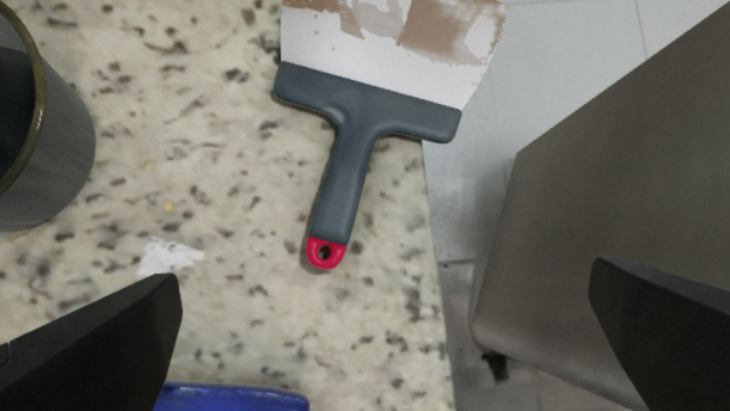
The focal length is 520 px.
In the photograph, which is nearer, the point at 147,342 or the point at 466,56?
the point at 147,342

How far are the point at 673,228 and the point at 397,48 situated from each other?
1.286 ft

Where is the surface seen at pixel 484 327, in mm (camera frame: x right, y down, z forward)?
(261, 267, 1132)

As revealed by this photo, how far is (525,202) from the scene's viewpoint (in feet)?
3.665

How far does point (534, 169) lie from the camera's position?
1.123 m

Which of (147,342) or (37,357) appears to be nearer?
(37,357)

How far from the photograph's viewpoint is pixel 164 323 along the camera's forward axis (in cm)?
9.7

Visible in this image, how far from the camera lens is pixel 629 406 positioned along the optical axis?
603 millimetres

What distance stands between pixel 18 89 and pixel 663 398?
1.306 ft

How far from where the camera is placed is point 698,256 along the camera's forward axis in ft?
1.709

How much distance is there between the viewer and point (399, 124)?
0.379 metres

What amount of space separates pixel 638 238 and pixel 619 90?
296 mm

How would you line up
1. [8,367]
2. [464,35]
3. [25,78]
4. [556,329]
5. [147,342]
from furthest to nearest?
1. [556,329]
2. [464,35]
3. [25,78]
4. [147,342]
5. [8,367]

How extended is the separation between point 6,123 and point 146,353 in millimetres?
331

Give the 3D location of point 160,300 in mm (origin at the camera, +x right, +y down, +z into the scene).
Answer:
(-38, 18, 95)

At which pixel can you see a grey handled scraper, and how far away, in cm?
(400, 77), 39.1 cm

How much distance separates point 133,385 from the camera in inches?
3.35

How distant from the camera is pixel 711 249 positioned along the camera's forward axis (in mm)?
505
